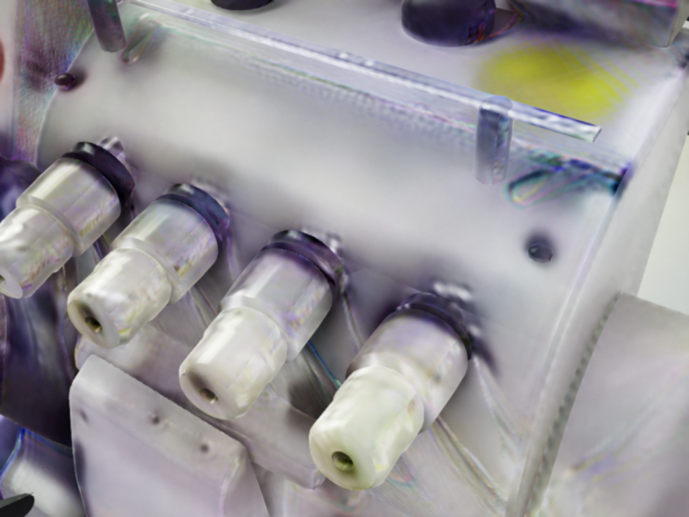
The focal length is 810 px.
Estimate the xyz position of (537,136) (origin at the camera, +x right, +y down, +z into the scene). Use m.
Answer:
(0.048, -0.030, 0.201)

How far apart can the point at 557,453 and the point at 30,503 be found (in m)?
0.176

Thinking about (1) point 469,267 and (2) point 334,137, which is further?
(2) point 334,137

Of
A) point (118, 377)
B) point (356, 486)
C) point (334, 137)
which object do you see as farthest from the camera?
point (118, 377)

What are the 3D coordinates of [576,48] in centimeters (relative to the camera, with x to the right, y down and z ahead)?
(6.7, -6.1, 23.5)

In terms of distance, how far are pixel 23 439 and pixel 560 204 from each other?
24.4cm

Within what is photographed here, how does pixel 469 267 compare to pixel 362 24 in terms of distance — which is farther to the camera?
pixel 362 24

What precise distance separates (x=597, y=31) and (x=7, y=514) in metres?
0.241

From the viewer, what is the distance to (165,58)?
0.239 metres

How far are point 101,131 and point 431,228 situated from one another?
4.13 inches

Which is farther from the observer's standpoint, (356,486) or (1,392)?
(1,392)

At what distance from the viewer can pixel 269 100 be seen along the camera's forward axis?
0.223 meters

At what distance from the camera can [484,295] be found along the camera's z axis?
18.8cm

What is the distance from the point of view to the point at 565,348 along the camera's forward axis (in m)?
0.195

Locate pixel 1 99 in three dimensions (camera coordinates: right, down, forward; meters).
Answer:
(-0.102, -0.047, 0.241)

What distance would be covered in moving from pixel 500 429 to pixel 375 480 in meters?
0.046

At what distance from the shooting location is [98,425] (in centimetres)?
25.9

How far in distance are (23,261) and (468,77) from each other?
127 mm

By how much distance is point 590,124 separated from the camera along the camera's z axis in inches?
6.56

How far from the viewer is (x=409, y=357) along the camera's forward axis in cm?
17.3

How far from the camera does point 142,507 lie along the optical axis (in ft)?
0.861

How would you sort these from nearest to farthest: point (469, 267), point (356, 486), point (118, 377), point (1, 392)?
point (356, 486) < point (469, 267) < point (118, 377) < point (1, 392)

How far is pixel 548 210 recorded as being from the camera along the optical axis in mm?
190
